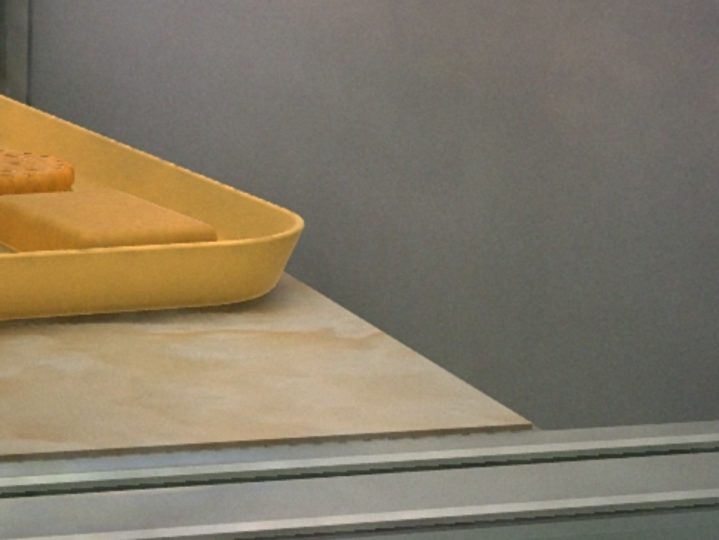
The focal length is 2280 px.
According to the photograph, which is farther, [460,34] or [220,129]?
[220,129]

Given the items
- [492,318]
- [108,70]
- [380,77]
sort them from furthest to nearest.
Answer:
1. [108,70]
2. [380,77]
3. [492,318]

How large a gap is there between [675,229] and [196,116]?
1.193 ft

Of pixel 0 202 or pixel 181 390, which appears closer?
pixel 181 390

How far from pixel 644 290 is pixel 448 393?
0.356 feet

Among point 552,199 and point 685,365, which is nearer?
point 685,365

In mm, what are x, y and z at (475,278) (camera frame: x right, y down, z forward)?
(32, 2, 624)

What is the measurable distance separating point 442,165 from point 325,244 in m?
0.098

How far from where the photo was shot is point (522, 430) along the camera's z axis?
0.423 meters

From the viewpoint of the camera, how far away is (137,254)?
0.481 meters

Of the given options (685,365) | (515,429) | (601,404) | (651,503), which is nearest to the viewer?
(651,503)

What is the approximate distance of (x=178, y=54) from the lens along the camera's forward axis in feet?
2.867

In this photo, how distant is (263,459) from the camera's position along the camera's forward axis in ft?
1.275

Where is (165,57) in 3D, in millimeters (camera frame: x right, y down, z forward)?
(-76, -83, 891)

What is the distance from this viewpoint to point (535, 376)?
1.937ft

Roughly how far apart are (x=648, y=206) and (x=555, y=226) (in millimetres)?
49

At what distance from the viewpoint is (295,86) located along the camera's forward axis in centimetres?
75.3

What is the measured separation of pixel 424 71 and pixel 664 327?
152mm

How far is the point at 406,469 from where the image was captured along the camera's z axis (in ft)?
1.315

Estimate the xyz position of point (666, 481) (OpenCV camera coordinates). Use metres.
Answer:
(0.052, 0.036, 0.388)

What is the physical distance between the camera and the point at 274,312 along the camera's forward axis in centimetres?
50.2

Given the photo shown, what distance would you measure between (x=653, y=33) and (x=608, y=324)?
0.238ft

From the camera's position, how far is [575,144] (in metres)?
0.565
